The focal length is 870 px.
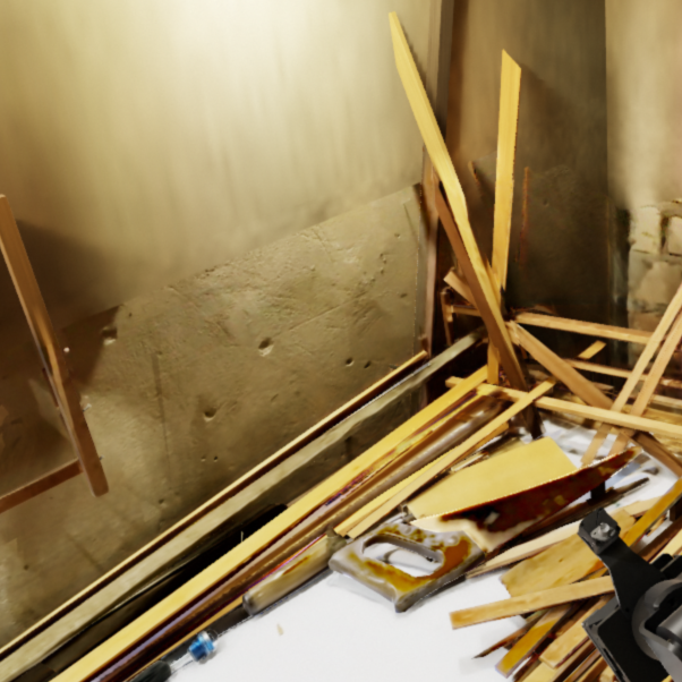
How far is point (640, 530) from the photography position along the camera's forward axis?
41.13 inches

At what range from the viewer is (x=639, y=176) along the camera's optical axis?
169.0 centimetres

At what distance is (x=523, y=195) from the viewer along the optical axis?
1.552 m

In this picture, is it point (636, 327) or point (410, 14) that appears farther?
point (636, 327)

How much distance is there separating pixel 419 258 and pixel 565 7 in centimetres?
57.5

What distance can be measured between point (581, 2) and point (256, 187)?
0.824 metres

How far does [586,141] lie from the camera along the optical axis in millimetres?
1664

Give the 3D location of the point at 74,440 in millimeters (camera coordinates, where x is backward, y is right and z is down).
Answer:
(-970, -278, 103)

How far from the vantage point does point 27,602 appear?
3.411ft

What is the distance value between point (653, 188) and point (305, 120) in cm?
85.0

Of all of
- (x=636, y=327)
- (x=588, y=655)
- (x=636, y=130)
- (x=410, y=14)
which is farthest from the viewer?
(x=636, y=327)

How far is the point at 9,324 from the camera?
0.950 m

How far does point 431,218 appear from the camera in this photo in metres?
1.348

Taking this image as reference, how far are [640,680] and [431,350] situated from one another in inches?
31.00

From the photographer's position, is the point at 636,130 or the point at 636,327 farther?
the point at 636,327

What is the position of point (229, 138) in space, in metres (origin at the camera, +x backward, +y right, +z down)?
(-1.084, -0.134, -0.251)

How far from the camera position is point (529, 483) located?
1.185 meters
